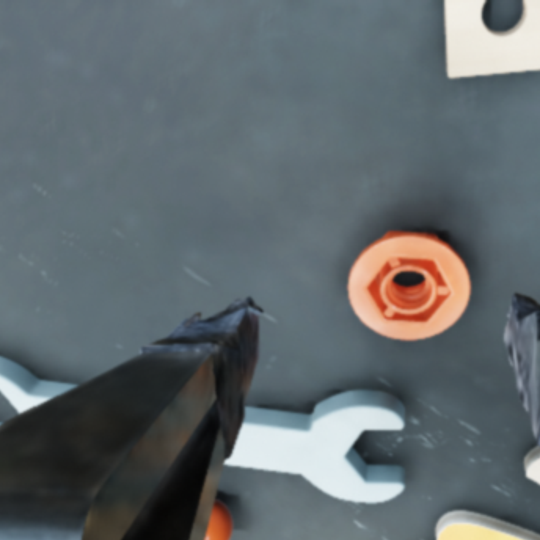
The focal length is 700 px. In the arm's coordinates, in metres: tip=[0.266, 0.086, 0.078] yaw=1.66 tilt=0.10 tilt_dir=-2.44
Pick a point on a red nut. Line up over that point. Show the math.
Red nut: pixel (441, 267)
Spot straight below the gripper: (389, 199)
Gap right in the picture ≈ 0.015 m
Gap up in the picture ≈ -0.013 m
Picture right, in the arm's axes = (cos(yaw), sin(yaw)) = (cos(1.66), sin(1.66)) = (-0.089, 0.996)
Picture up, in the arm's axes = (-sin(yaw), cos(yaw)) = (-0.996, -0.089)
Move = gap right · picture right + gap up · picture up = 0.015 · (-0.089, 0.996) + (-0.013) · (-0.996, -0.089) = (0.012, 0.016) m
Target = tip + move = (0.266, 0.086) + (0.012, 0.016) = (0.278, 0.102) m
Length of the move = √(0.012² + 0.016²) = 0.02000 m
Lined up before moving (within 0.02 m)? 0.02000 ≥ 0.02, so no
